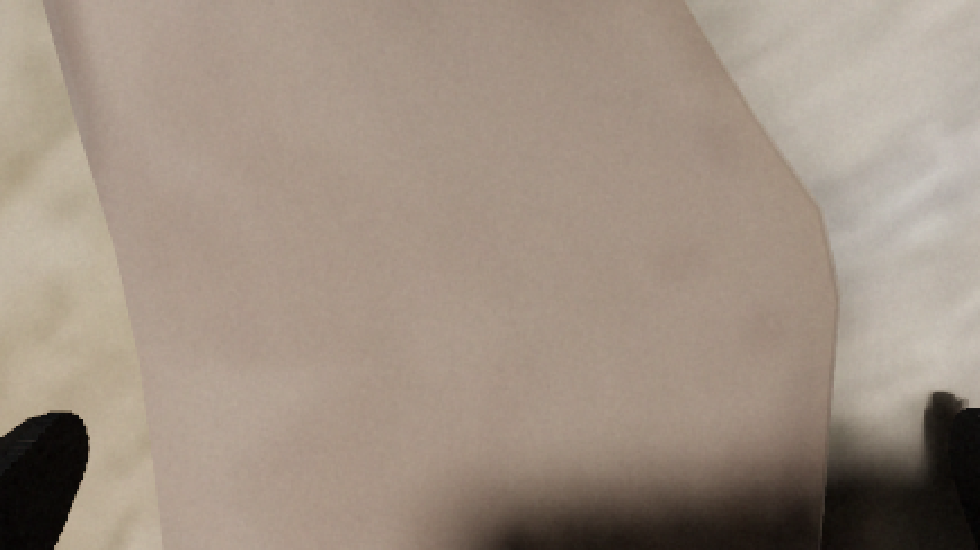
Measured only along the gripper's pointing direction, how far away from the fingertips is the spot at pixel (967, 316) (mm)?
8 millimeters ahead.

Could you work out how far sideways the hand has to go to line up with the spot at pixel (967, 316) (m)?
Around 0.051 meters to the right.

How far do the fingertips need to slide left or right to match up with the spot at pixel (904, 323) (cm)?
For the spot at pixel (904, 323): 4.5 centimeters to the right.

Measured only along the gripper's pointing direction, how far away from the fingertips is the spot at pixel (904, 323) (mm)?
Approx. 9 millimeters.

